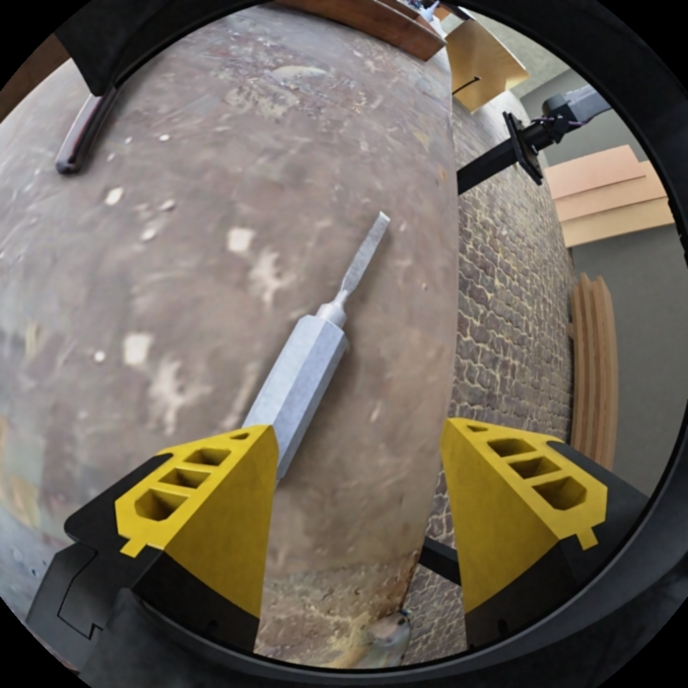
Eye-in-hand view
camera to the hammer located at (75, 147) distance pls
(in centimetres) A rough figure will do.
10 cm

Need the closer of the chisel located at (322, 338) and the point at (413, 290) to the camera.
the chisel located at (322, 338)

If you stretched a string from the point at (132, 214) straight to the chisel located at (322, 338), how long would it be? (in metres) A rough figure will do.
0.14 m

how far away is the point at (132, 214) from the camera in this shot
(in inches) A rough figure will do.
5 in

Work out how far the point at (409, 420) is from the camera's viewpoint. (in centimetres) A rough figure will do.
21 cm

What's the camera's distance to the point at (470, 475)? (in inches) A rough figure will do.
3 in

